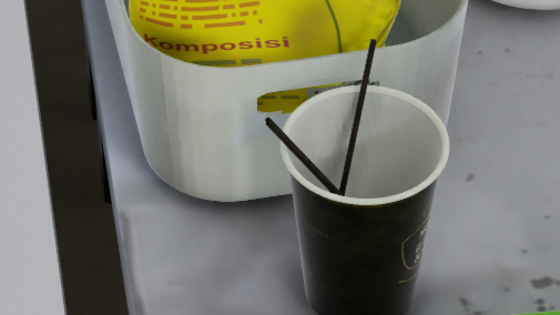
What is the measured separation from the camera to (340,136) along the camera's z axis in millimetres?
1250

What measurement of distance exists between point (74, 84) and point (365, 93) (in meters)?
1.250

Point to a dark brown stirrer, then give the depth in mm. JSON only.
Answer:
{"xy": [363, 95], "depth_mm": 1232}

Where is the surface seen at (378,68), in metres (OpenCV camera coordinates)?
(0.044, -0.040, 1.256)

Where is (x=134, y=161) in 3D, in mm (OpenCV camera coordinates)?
(-69, 2, 1338)

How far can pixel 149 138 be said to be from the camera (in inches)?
51.50

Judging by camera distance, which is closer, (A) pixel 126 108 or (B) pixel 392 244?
(B) pixel 392 244

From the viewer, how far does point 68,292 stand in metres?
2.285

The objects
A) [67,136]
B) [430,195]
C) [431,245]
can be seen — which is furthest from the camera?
[67,136]

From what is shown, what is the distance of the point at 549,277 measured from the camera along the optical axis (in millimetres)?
1284

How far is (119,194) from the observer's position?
1.322 meters

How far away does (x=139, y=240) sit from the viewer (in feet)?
4.267

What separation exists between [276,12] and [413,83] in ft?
0.239

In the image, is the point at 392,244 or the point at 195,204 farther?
the point at 195,204

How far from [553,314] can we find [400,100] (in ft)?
0.381

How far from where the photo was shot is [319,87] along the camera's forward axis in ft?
4.140

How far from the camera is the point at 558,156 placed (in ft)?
4.397

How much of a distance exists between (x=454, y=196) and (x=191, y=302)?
14.0 cm
